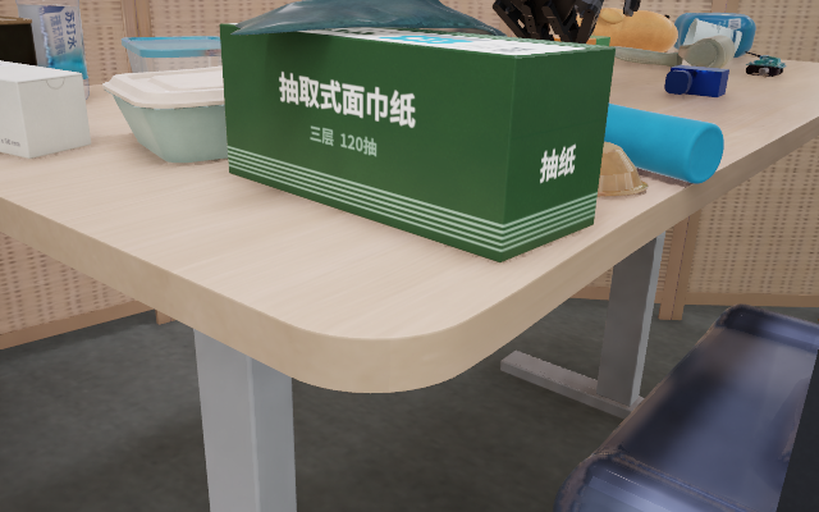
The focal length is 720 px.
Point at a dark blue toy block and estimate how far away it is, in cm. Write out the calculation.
Position in the image: (690, 83)
Opposite edges: (665, 78), (726, 83)
Size in pixels = sqrt((726 - 665)^2 + (83 - 78)^2) = 61 px
Physical size ≈ 7.8 cm
Distance = focal length * physical size / size in pixels = 720 * 7.8 / 61 = 92.1 cm
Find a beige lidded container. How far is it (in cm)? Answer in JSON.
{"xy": [179, 94], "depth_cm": 50.0}
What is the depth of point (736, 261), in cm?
196.8
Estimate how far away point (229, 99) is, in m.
0.480
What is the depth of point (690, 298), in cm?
200.3
